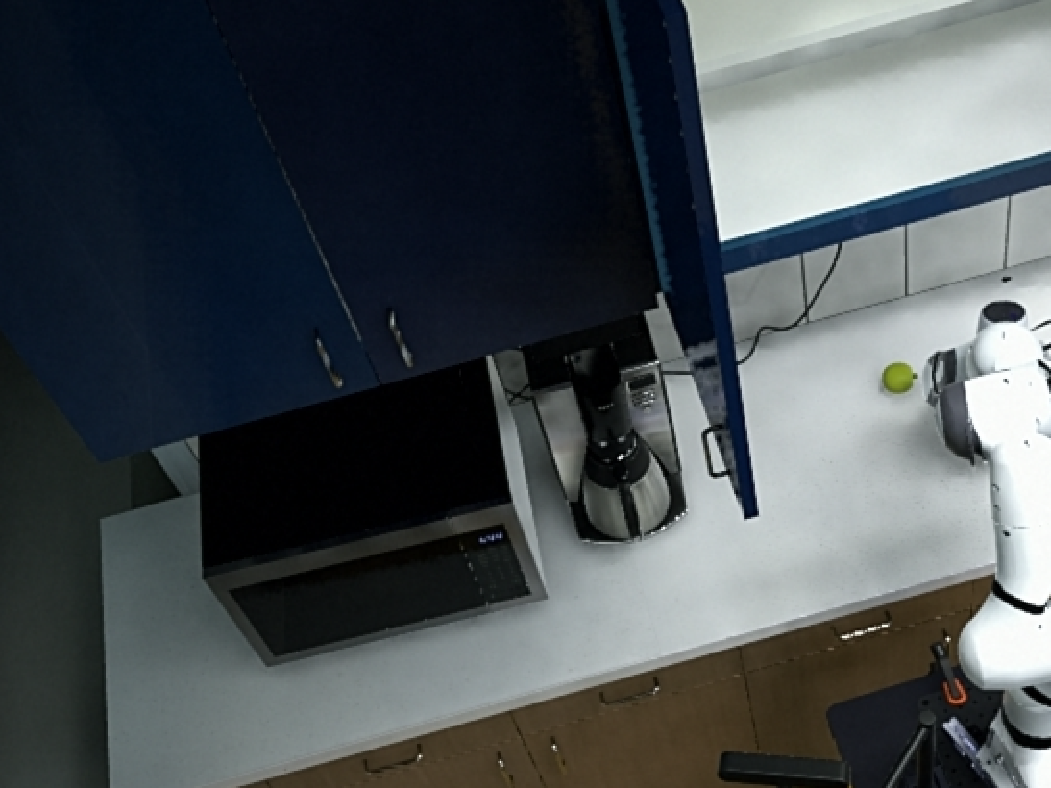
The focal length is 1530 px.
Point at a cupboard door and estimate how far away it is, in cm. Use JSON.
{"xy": [408, 131], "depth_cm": 194.1}
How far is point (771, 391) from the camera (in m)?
2.92
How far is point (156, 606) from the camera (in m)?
2.82
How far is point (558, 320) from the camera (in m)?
2.28
